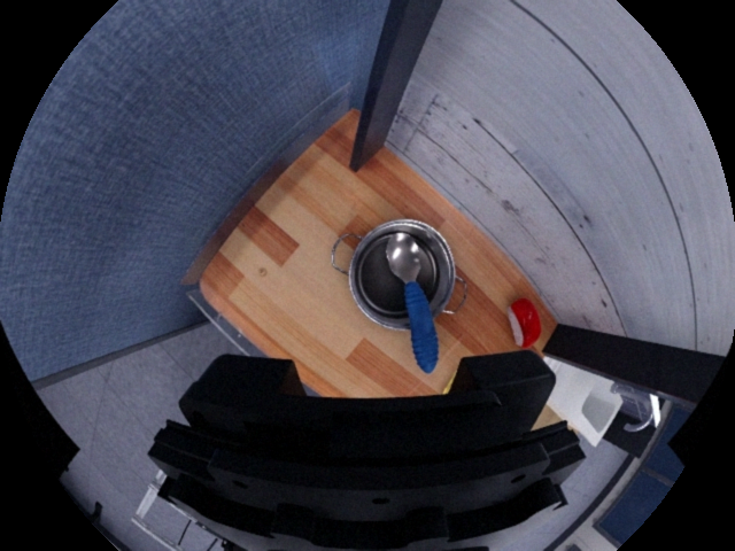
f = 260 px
Q1. Along the viewing direction, how far away is pixel (311, 367)? (in millimeters) Just the number.
A1. 246

Q2. Along the viewing direction, how far away is the silver metal pot seen at (383, 290)? (in millimeters) Just the number.
A2. 252

Q3. Along the viewing direction, how far away is the spoon seen at (403, 251)? (in millimeters) Just the number.
A3. 251

Q4. Along the viewing direction, how far away is pixel (360, 189)? (in millimeters) Just the number.
A4. 251

Q5. Along the viewing direction, how far away is pixel (391, 230)? (in millimeters) Just the number.
A5. 241

Q6. Along the viewing direction, how far away is pixel (103, 392)? (in millimeters) Just the number.
A6. 705

